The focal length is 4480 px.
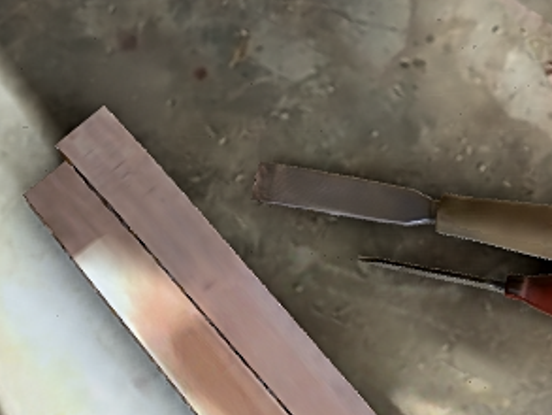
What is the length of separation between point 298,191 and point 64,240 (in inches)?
5.47

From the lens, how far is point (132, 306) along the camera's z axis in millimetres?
2574

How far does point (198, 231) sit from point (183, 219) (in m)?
0.011

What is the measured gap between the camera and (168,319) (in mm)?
2571

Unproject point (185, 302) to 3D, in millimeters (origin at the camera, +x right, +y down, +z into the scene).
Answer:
(-52, 55, 2572)

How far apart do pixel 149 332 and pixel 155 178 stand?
0.297 feet

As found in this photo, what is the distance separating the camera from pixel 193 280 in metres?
2.573

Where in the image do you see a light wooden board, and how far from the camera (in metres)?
(151, 308), 2.573 metres

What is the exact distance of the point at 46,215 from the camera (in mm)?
2589

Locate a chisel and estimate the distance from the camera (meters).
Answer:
(485,225), 2.575 meters

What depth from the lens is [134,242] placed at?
258.2 cm

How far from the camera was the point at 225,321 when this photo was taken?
2.566m

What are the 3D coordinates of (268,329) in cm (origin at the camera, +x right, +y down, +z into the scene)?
(-0.4, 6.9, 256.4)

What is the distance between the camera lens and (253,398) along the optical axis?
255.7cm

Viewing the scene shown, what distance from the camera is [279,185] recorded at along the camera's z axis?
2608mm
